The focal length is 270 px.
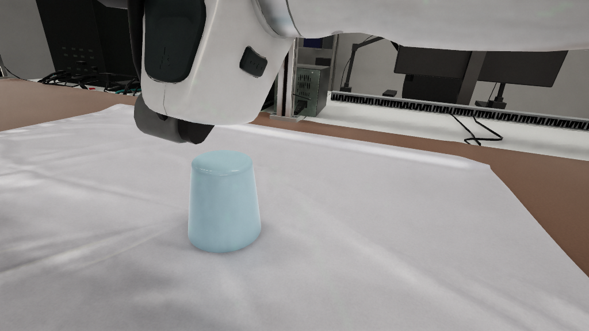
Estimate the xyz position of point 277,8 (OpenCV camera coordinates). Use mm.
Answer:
(-6, -57, 96)

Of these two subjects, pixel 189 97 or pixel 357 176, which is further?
pixel 357 176

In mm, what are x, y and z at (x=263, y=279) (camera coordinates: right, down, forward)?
(-27, 100, 234)

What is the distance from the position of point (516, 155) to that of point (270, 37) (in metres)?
0.719

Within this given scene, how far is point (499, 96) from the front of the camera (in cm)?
112.9

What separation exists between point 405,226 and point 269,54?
276mm

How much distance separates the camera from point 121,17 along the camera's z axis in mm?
1061

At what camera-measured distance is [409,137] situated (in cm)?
68.3

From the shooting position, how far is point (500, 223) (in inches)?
13.37

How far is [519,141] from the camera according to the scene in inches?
30.50

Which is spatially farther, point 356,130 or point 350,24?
point 356,130

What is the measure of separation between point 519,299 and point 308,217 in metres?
0.209

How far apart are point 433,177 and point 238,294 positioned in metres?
0.381

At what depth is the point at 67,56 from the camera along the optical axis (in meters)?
1.061

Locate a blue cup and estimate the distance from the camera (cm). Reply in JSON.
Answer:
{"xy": [210, 224], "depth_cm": 24.9}

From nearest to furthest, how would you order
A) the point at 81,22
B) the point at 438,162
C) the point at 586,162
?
the point at 438,162 < the point at 586,162 < the point at 81,22

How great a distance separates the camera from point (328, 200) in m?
0.364

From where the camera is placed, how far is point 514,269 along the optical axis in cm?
26.6
